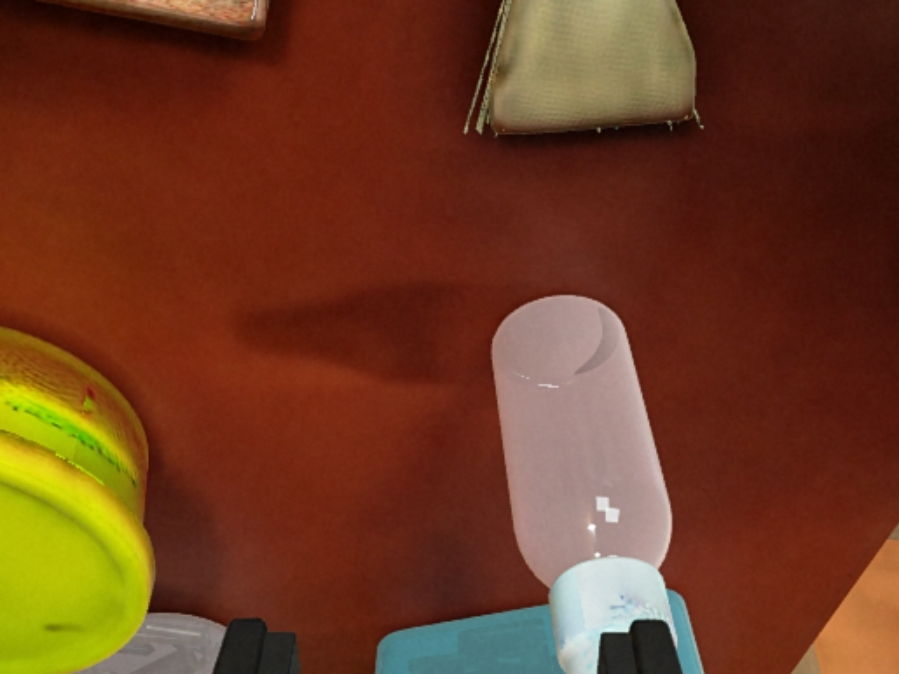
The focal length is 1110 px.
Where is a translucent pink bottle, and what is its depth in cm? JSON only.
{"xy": [555, 444], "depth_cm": 21.5}
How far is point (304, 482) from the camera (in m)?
0.289
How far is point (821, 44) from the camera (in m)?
0.205
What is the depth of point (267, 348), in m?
0.254
